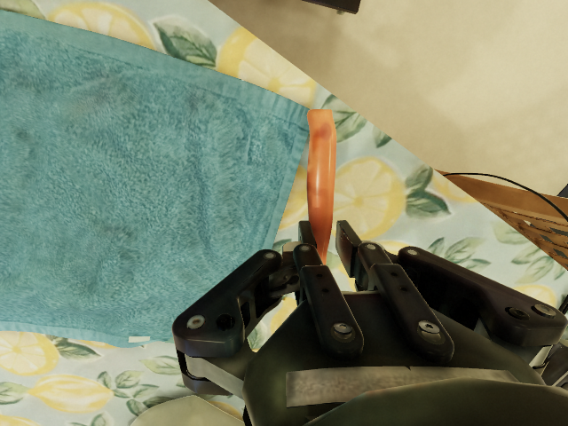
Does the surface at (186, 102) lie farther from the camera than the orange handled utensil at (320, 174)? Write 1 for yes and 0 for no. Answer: 1
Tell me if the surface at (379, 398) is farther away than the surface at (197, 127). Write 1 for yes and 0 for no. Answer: 0
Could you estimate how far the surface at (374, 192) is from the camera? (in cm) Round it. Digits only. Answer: 22
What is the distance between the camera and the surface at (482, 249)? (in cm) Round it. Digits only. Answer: 24
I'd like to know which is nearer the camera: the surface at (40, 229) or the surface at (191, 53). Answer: surface at (191, 53)
